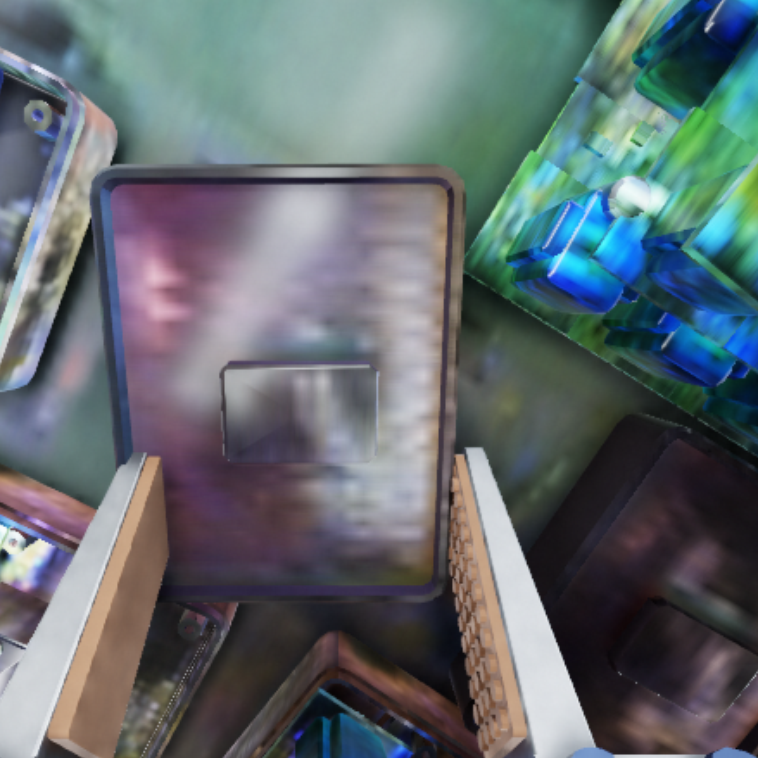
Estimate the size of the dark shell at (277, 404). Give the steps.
Physical size ~ 9.4 cm
Endpoints: (277, 164), (277, 602)
Size in pixels = 602 - 164 = 438 px
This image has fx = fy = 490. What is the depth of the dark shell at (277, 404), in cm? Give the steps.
Depth = focal length * physical size / size in pixels = 490 * 9.4 / 438 = 10.5 cm
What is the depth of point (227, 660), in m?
0.146
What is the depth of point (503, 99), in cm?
11.9
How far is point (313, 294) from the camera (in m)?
0.101
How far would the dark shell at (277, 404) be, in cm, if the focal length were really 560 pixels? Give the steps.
Depth = focal length * physical size / size in pixels = 560 * 9.4 / 438 = 12.0 cm
